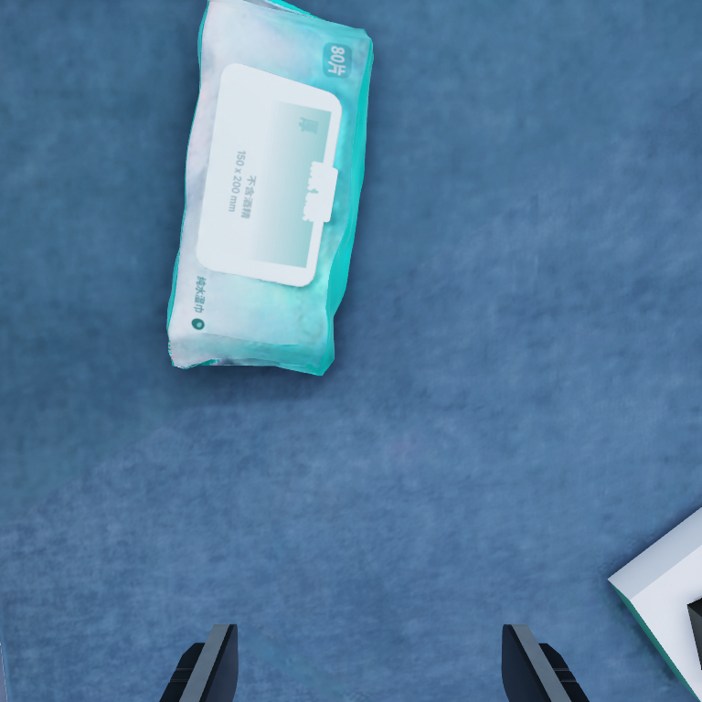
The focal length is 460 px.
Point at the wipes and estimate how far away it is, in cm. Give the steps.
Pixel: (277, 125)
Endpoints: (251, 365), (292, 4)
Span in the image = sqrt((292 - 251)^2 + (365 - 4)^2) = 363 px
Real span ≈ 19.9 cm
Depth = focal length * real span / span in the image = 460 * 19.9 / 363 = 25.2 cm
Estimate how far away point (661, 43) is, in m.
0.304
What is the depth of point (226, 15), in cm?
23.6
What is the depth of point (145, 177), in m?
0.285
